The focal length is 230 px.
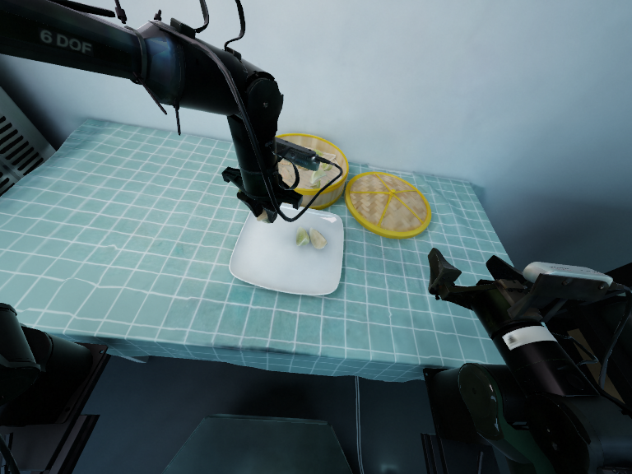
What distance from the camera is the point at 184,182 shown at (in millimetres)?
607

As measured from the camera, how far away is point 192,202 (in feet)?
1.855

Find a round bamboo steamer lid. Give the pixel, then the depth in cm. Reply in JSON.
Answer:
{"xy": [377, 207], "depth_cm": 62.1}

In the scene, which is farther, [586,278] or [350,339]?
[350,339]

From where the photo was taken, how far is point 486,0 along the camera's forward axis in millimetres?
465

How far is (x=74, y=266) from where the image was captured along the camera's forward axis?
43.5cm

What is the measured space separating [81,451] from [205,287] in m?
0.257

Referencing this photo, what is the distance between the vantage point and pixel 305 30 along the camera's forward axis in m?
0.515

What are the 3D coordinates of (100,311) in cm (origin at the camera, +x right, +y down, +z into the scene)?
(-37.4, 12.9, 39.7)

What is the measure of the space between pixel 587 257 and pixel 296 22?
5.446 feet

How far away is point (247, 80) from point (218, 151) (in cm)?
54.2

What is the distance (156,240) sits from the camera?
492 mm

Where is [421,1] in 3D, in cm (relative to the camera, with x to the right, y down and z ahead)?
(21.8, -48.6, 47.0)

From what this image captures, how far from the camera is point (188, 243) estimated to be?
499 millimetres

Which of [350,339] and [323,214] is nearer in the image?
[350,339]

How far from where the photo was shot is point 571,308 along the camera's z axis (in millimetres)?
1006

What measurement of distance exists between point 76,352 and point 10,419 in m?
0.076
